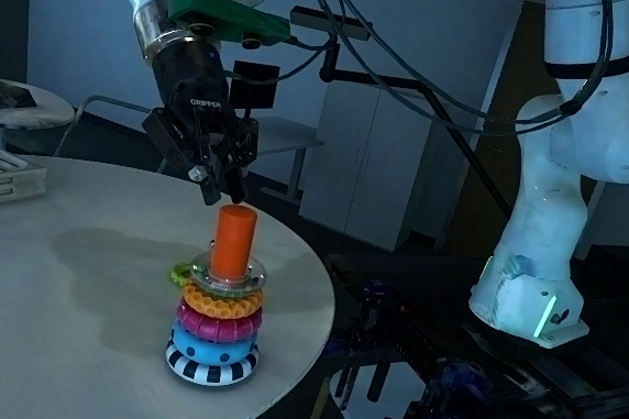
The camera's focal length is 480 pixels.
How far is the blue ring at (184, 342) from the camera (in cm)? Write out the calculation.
Actual span: about 9.0 cm
Opposite edges: (171, 337), (252, 350)
Span in pixels = sqrt((252 - 171)^2 + (350 - 337)^2) = 82 px
Distance = focal length * actual span / span in pixels = 480 * 9.0 / 82 = 52.7 cm
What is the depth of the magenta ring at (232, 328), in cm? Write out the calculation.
Actual span: about 9.1 cm
Opposite edges: (177, 316), (259, 327)
Span in pixels = sqrt((259 - 177)^2 + (327 - 316)^2) = 83 px
Distance = focal length * actual span / span in pixels = 480 * 9.1 / 83 = 52.6 cm
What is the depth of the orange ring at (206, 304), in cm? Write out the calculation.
Actual span: about 8.2 cm
Opposite edges: (183, 294), (259, 307)
Span in pixels = sqrt((259 - 183)^2 + (307 - 294)^2) = 77 px
Distance = focal length * actual span / span in pixels = 480 * 8.2 / 77 = 51.1 cm
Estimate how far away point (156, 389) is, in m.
0.510
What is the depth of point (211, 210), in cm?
102.7
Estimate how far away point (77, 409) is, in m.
0.462
